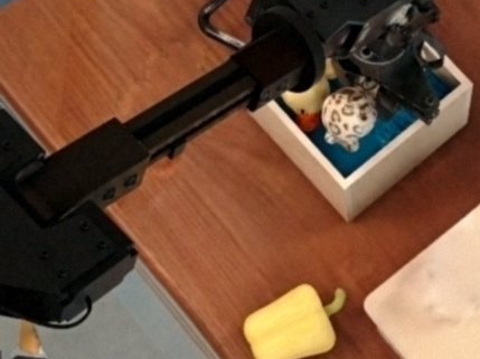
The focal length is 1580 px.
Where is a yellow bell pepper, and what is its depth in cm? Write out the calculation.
Pixel: (274, 334)
Endpoints: (250, 347), (342, 304)
Size in the image = sqrt((342 - 250)^2 + (347 - 304)^2) = 102 px
True size ≈ 6.9 cm
Depth = focal length * true size / size in the image = 1580 * 6.9 / 102 = 106.9 cm
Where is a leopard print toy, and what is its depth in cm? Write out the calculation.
Pixel: (355, 107)
Endpoints: (324, 101), (375, 121)
Size in the image = sqrt((375 - 324)^2 + (121 - 101)^2) = 55 px
True size ≈ 3.6 cm
Depth = focal length * true size / size in the image = 1580 * 3.6 / 55 = 103.4 cm
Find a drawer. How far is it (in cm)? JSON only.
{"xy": [389, 157], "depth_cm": 106.1}
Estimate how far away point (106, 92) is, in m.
1.16
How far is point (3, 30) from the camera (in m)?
1.18
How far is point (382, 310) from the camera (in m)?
1.00
